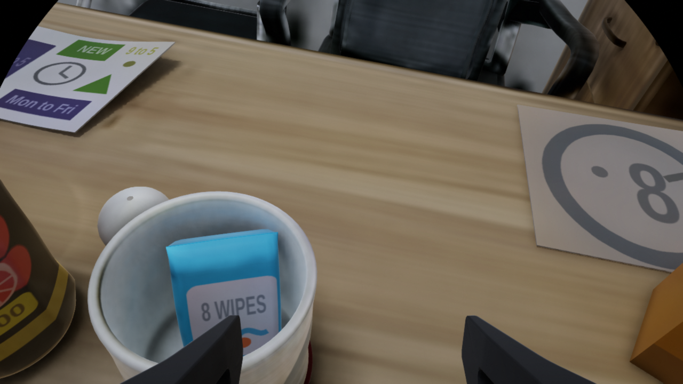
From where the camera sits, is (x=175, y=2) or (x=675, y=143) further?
(x=175, y=2)

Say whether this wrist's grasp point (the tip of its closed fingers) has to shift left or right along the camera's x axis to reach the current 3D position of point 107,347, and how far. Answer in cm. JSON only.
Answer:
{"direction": "left", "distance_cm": 8.7}

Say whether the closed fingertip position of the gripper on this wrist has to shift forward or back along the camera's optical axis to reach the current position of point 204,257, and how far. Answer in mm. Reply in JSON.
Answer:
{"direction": "forward", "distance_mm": 74}

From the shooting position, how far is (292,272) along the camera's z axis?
0.762 ft

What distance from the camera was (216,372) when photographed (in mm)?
105

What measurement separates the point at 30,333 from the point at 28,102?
240mm

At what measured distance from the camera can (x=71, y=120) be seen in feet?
1.237

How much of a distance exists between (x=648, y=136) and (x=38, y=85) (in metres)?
0.567

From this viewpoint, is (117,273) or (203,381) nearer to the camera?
(203,381)

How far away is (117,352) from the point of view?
16.5cm

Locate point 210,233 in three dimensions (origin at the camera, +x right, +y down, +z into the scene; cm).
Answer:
(-6.7, 2.1, 23.7)

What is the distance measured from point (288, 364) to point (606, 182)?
1.090 ft

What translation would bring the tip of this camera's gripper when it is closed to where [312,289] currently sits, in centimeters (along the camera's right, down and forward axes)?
(-1.5, 0.0, 6.0)

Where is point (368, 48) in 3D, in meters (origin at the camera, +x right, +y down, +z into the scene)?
(0.061, -0.321, 1.036)

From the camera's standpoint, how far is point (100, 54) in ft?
1.451

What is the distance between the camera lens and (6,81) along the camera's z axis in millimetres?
408

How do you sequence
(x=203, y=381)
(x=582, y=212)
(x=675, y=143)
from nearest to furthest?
(x=203, y=381) < (x=582, y=212) < (x=675, y=143)

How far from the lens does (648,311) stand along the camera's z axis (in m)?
0.310

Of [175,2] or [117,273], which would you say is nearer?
[117,273]

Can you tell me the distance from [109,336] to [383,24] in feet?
3.119

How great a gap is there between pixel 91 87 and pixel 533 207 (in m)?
0.386

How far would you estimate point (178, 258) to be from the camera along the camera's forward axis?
0.661ft

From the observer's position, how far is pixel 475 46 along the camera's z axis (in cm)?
101.3

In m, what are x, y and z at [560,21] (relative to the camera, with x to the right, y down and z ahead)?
(0.441, -0.345, 0.937)

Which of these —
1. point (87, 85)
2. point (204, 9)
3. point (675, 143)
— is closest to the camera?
point (87, 85)

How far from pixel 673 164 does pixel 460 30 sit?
64.3 cm

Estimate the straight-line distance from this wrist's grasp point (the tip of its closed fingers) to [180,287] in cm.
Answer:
10.8
